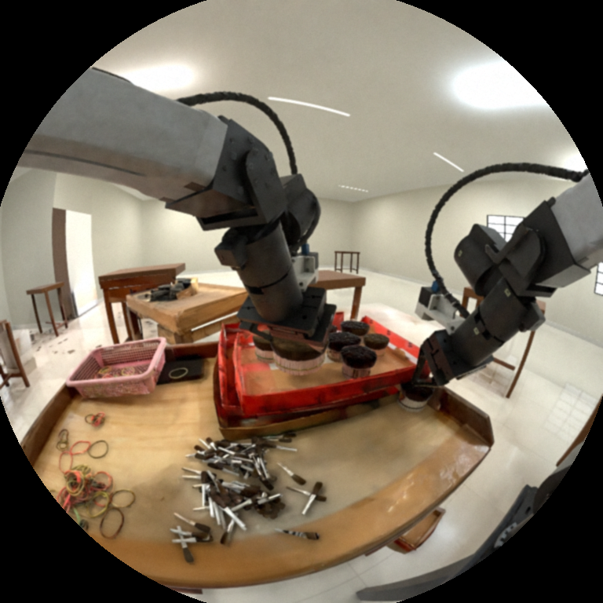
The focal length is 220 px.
nearer the camera, the black rectangular slab @ 199,367 or the pink plastic basket @ 145,376: pink plastic basket
camera range to the point at 108,375 (centimetres): 32.6
the point at 135,123 z distance from camera (centimetres): 6.0
line length the point at 135,123 to the black rectangular slab @ 199,367 (centimetres): 46.1
the point at 513,258 distance from viewpoint (centimetres): 11.8
the point at 133,169 range from camera (centimetres): 7.8
the point at 248,370 distance to camera (centimetres): 36.2
the point at 316,415 observed depth (centimetres): 28.3
